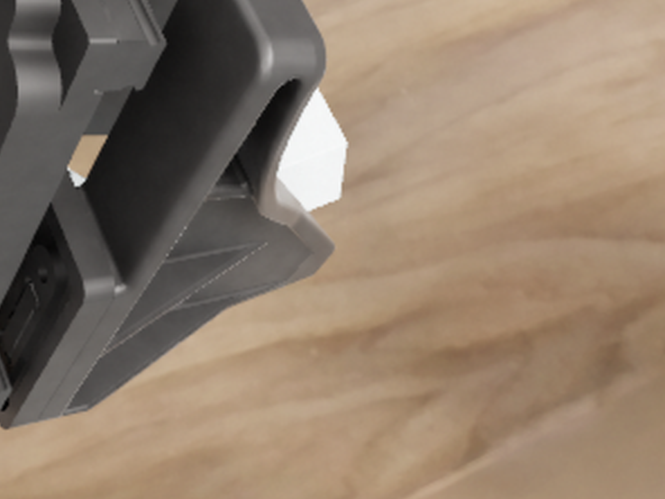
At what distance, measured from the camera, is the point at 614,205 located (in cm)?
39.3

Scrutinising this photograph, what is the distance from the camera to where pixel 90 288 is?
15.3cm

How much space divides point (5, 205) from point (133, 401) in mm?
221

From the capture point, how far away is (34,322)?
16.8cm

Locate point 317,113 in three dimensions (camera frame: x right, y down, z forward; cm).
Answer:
(-0.4, -3.3, 25.1)

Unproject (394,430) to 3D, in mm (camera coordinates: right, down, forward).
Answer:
(21, 62, 351)

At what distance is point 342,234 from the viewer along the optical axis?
381 millimetres

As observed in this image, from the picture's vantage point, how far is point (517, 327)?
370mm

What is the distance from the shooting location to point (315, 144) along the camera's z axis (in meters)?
0.247

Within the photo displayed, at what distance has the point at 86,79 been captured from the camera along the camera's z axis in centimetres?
12.3

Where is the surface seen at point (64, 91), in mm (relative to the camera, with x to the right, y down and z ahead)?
(-32, -19, 124)

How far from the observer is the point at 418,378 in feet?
1.179

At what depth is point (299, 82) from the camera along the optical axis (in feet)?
0.423

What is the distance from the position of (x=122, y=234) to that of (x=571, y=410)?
0.790 ft

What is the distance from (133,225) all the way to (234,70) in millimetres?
35

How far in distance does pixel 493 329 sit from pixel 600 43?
0.135 metres
